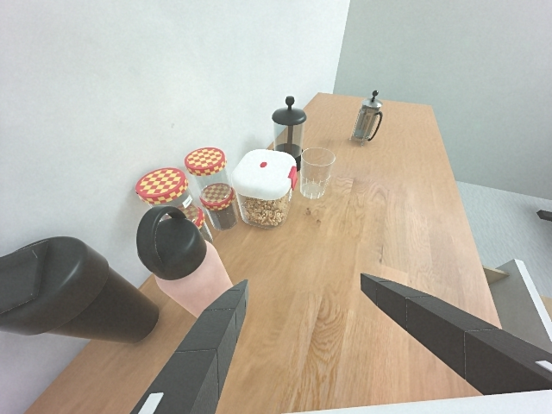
Q: lateral offset of the clear cereal container located at <257, 185> from the gripper fingers in centimetres? Just the number. Positive means right.
A: -4.7
Q: Is the black drink container located at <122, 317> inside 13 cm of the manipulator's finger tips? (Y/N)
A: N
Q: What's the along-axis gap between the gripper tips and the clear jar located at <209, 191> in centimetres? Just the number.
A: 25.4
Q: The clear jar located at <209, 191>: lateral and vertical shift needed to align the TCP in centimetres? Just the number. Positive means right and down.
A: -14.5, -8.7
Q: gripper to the spot at pixel <174, 341> move?? left right up down fwd back
Answer in centimetres. Just the number. Positive means right and down and forward.
A: -18.8, +17.7, +19.9
Q: Looking at this frame, how far are the fingertips from the spot at pixel <391, 253> in centimetres? Just the number.
A: 39.2
Q: side-to-side offset of the spot at pixel <31, 220> from fingertips
Answer in centimetres. Just the number. Count right as positive.
A: -30.5
